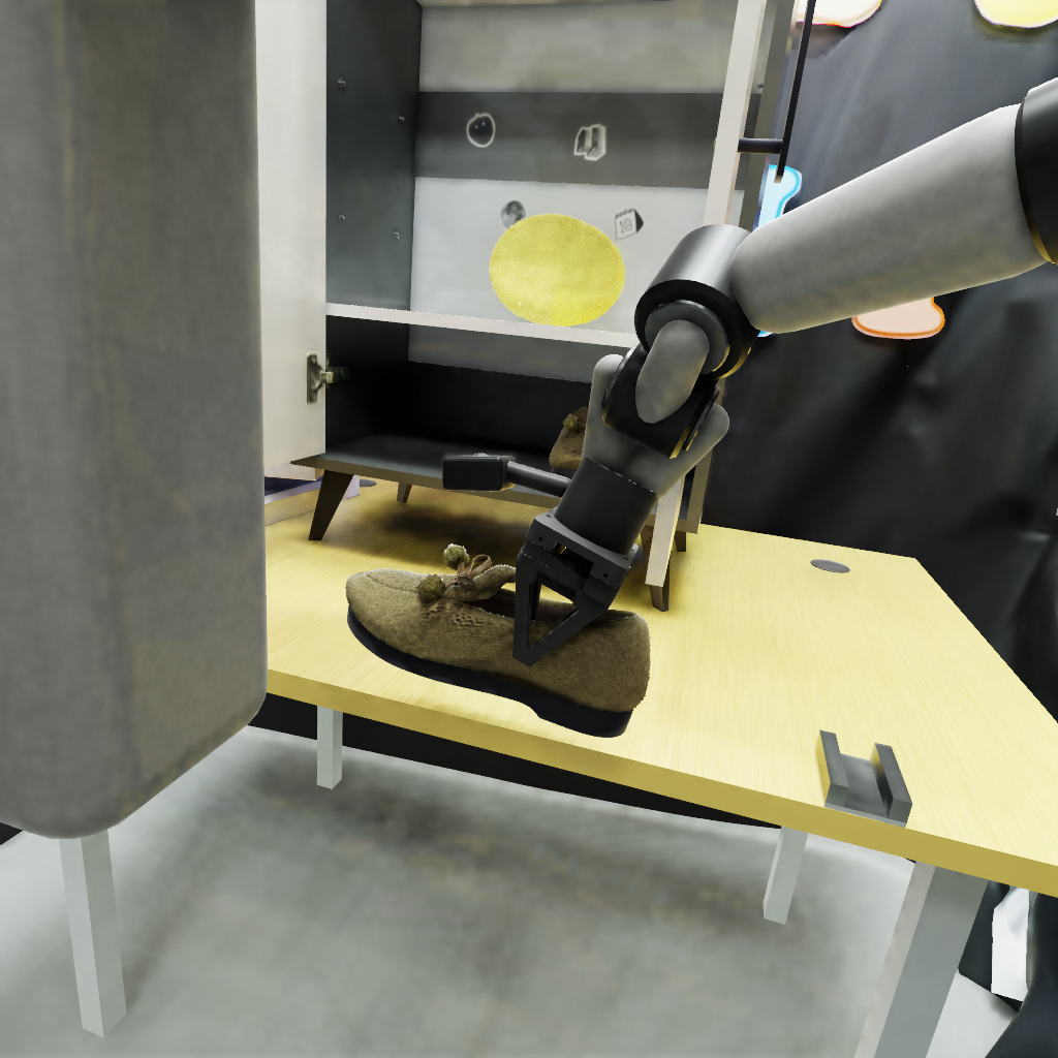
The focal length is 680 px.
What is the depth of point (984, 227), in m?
0.248
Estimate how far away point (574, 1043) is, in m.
1.062
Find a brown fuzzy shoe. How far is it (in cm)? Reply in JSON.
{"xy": [613, 672], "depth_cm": 46.0}
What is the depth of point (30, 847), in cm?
132.8
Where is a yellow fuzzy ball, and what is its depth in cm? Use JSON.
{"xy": [567, 286], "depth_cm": 87.8}
